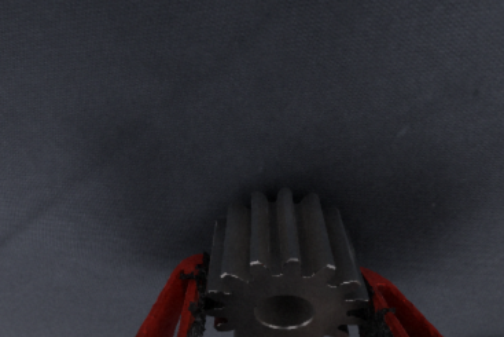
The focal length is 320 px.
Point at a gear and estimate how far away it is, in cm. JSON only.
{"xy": [280, 257], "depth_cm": 7.7}
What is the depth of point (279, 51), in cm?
7.2
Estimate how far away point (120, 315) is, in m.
0.144
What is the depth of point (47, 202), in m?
0.106
